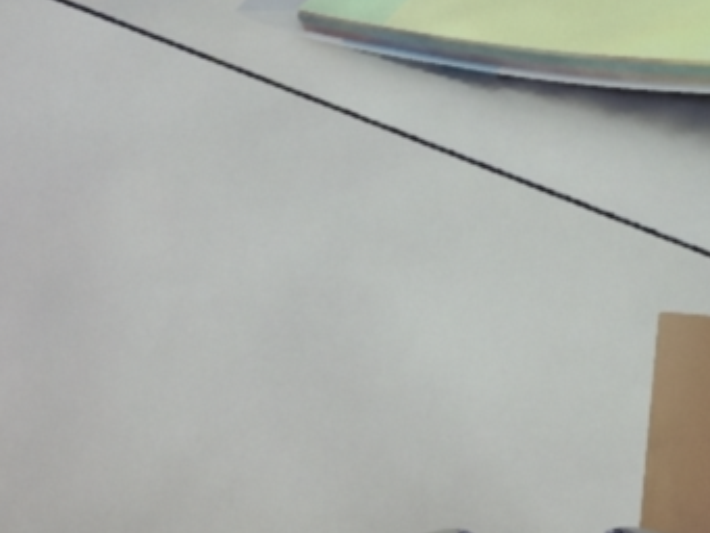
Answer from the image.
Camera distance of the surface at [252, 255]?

approximately 45.2 centimetres

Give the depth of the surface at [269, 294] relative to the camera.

approximately 43.7 centimetres

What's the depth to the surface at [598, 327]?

approximately 39.4 centimetres

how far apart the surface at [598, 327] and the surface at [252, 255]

approximately 12.9 centimetres

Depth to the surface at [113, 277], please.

approximately 46.1 centimetres

